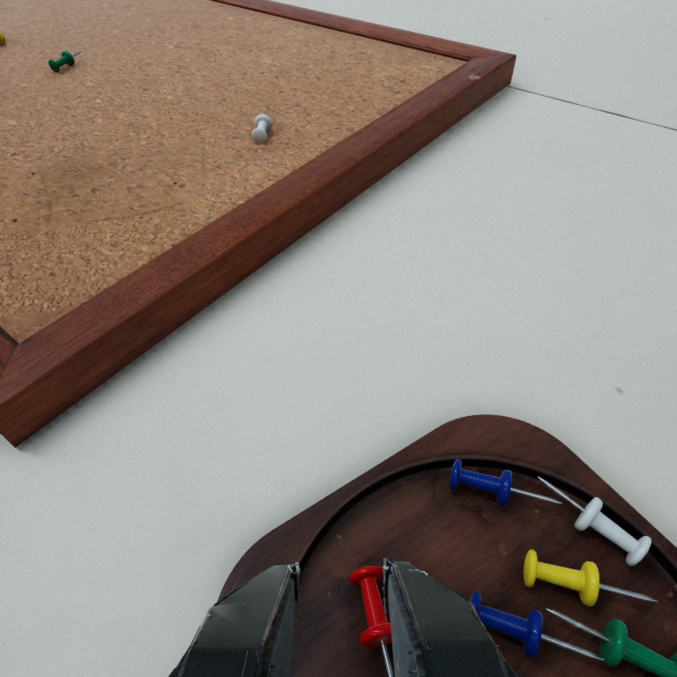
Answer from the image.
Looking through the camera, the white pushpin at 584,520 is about 102 mm away.
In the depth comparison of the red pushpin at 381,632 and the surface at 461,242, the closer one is the red pushpin at 381,632.
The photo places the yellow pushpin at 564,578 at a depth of 96 mm.
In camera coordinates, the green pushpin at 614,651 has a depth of 87 mm.
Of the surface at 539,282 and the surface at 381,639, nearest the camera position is the surface at 381,639.
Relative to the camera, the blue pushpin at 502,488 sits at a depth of 107 mm.
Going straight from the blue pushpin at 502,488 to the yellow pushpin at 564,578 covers 19 mm.
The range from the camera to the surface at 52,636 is 107 mm.
